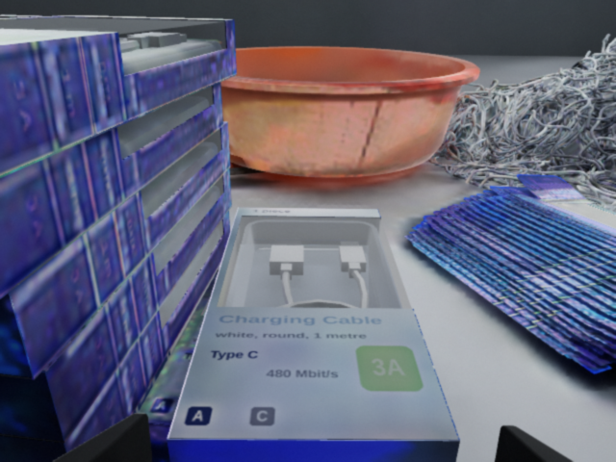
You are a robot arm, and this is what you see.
hey which is further back, the packed carton located at (74, 389) or the orange plastic basin located at (350, 102)
a) the orange plastic basin
b) the packed carton
Answer: a
Where along the depth axis is the flat blue carton located at (476, 234), counting from the camera?
a) 195 mm
b) 374 mm
Answer: b
Q: distance between pixel (411, 72) and the flat blue carton located at (476, 234)?
a) 186 mm
b) 378 mm
Answer: b
Depth comparison between pixel (419, 449) and pixel (493, 121): which is farther?
a) pixel (493, 121)
b) pixel (419, 449)
Answer: a
what's the real distance the orange plastic basin located at (350, 102) to the packed carton located at (74, 389)
a) 380 mm
b) 210 mm
Answer: a
Estimate the distance between the camera and pixel (125, 217).
a) 38 mm
b) 21 mm
c) 133 mm
d) 71 mm
Answer: c
Compared with pixel (411, 72), is pixel (61, 320) farther from the camera?
a) No
b) Yes
Answer: a
